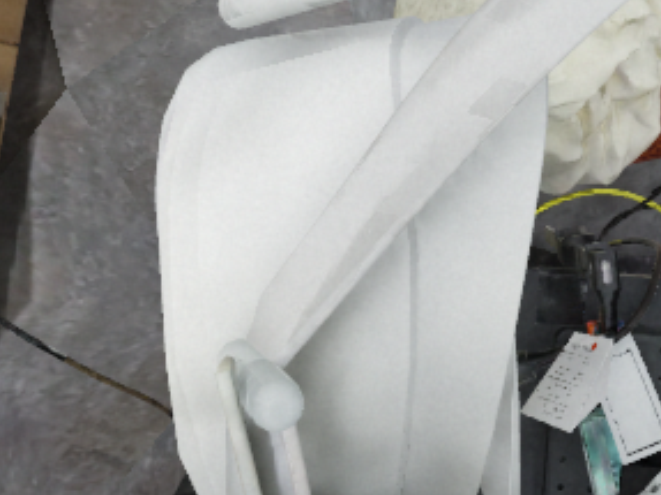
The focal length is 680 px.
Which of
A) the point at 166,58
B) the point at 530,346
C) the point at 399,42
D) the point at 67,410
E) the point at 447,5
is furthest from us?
the point at 67,410

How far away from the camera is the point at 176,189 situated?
143 millimetres

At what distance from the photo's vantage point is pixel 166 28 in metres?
1.35

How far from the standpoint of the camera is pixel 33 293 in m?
1.47

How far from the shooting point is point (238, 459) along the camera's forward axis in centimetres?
12.4

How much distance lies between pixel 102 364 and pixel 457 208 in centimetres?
144.6

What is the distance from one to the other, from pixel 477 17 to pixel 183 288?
82mm

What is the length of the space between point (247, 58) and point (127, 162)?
51.83 inches

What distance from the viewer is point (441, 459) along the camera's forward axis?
0.15m

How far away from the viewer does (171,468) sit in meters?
1.48

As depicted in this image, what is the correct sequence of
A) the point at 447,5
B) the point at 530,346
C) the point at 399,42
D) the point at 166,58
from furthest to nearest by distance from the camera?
the point at 166,58, the point at 447,5, the point at 530,346, the point at 399,42

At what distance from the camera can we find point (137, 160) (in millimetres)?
1399

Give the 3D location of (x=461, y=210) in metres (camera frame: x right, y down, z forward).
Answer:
(0.027, -0.008, 0.139)

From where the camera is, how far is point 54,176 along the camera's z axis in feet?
4.68

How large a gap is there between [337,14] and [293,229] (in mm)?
1253

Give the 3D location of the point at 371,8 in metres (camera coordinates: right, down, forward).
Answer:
(0.081, -0.467, 1.298)

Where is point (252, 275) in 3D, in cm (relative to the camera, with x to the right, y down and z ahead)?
(-1.6, 0.6, 14.2)

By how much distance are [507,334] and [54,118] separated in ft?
4.67

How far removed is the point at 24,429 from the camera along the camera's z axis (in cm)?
151.3

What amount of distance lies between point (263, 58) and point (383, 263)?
5.3 centimetres

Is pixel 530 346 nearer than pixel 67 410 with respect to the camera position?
Yes

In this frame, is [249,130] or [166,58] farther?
[166,58]

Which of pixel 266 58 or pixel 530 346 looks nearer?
pixel 266 58
